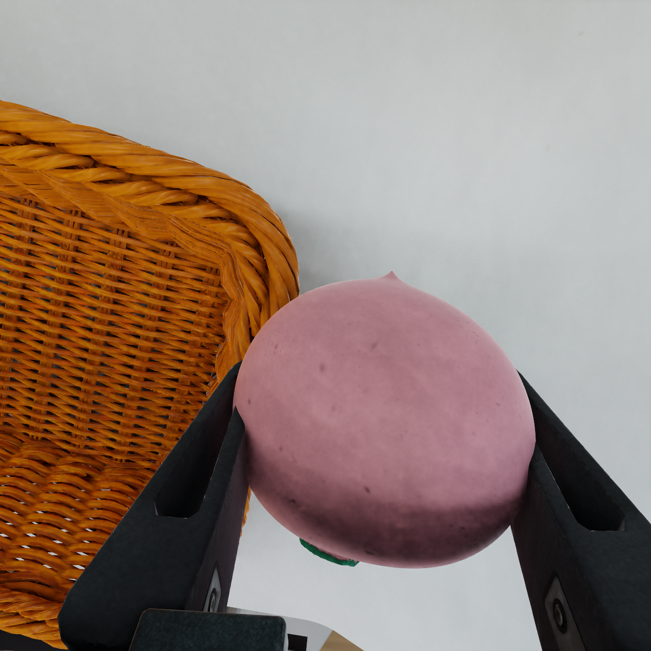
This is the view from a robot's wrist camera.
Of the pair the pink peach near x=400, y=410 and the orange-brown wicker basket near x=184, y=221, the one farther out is the orange-brown wicker basket.
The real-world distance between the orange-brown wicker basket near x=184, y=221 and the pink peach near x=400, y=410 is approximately 0.117 m.
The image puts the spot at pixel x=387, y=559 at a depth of 0.085 m.
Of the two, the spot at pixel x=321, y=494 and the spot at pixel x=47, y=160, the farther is the spot at pixel x=47, y=160.
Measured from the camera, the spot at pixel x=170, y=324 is 0.220 m away.
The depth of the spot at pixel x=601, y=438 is 0.239 m.
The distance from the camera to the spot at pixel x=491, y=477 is 0.078 m.
